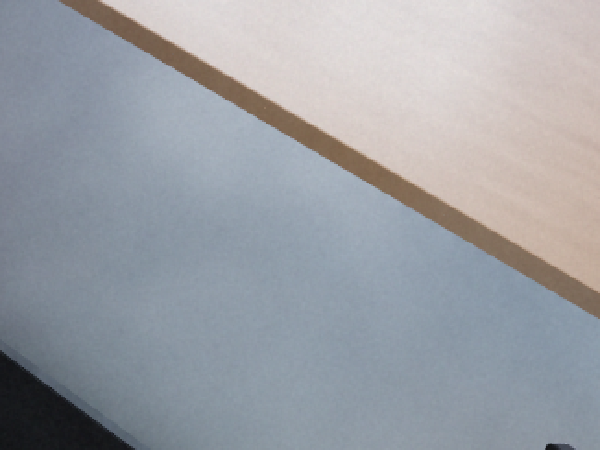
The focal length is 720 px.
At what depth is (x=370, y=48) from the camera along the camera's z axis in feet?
1.160

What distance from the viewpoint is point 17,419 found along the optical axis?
78.3 centimetres

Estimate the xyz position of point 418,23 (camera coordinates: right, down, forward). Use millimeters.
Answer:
(59, -101, 361)

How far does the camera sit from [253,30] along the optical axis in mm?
351

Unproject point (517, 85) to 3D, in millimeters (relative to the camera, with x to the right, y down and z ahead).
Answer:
(106, -68, 354)

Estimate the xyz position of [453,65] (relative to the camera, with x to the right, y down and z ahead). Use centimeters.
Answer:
(7.5, -7.8, 35.5)

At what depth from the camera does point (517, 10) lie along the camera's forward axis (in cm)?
36.8

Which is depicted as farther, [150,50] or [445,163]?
[150,50]

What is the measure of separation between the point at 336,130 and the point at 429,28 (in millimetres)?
74

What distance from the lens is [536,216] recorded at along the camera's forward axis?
1.092 ft

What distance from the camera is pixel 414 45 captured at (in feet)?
1.169

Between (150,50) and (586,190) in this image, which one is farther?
(150,50)

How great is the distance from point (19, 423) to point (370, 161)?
616 mm

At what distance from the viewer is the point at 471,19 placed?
1.195ft

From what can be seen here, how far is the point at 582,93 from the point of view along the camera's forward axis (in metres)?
0.356

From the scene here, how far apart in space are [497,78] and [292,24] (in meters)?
0.104

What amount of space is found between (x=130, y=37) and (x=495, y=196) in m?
0.198

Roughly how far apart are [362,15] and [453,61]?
0.165ft

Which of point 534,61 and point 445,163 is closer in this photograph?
point 445,163

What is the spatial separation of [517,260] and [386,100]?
0.098 metres

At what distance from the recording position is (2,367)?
799 millimetres
